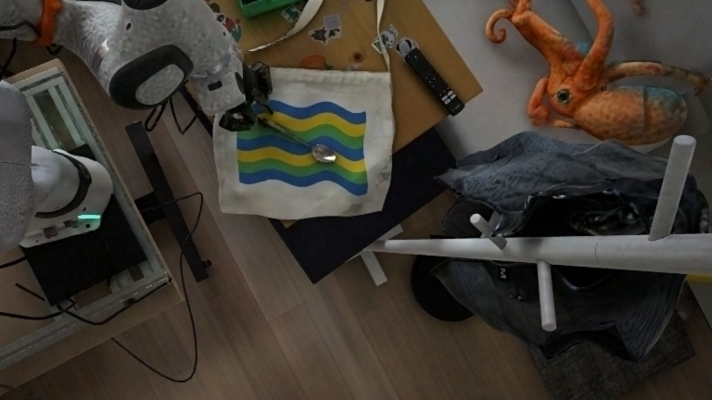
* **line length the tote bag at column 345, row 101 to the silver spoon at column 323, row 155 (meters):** 0.12
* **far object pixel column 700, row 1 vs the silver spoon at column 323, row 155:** pixel column 700, row 1
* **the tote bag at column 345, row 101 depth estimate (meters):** 0.96
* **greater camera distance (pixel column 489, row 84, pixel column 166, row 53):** pixel column 489, row 84
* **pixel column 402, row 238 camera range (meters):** 1.94
